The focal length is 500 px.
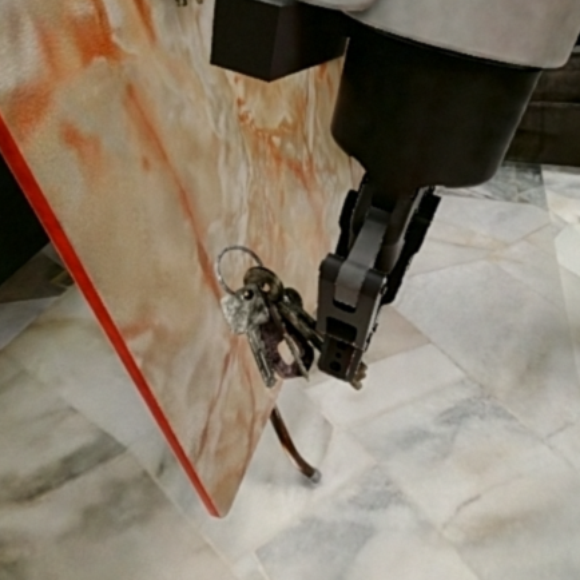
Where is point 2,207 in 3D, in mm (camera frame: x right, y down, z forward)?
(-595, -170, 1050)

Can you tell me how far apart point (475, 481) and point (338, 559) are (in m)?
0.291

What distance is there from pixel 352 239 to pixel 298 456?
75.2cm

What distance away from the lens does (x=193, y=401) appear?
550mm

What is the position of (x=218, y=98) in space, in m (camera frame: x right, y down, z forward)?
(-0.075, -0.202, 0.530)

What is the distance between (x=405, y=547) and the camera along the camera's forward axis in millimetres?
843

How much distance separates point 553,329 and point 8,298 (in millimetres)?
1427

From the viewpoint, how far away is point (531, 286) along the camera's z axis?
1.289 metres

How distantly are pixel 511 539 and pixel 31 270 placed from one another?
4.570 ft

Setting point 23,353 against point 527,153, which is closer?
point 23,353

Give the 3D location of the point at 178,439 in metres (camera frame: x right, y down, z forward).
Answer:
(-0.118, 0.157, 0.530)

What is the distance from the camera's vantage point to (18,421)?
109.4 centimetres

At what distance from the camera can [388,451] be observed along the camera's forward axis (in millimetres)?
976

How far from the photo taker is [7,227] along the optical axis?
3.513ft

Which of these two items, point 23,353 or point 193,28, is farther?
point 23,353

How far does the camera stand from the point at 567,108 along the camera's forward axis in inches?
60.88

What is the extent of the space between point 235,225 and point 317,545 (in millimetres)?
589

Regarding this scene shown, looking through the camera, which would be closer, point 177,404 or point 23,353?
point 177,404

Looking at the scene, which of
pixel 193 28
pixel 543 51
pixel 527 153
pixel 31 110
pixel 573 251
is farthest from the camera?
pixel 527 153

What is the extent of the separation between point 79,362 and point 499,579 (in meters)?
0.980

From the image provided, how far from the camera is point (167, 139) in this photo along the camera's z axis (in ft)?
1.492

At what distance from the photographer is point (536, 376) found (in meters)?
1.081

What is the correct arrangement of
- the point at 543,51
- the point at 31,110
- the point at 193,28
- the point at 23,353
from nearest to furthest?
the point at 543,51
the point at 31,110
the point at 193,28
the point at 23,353
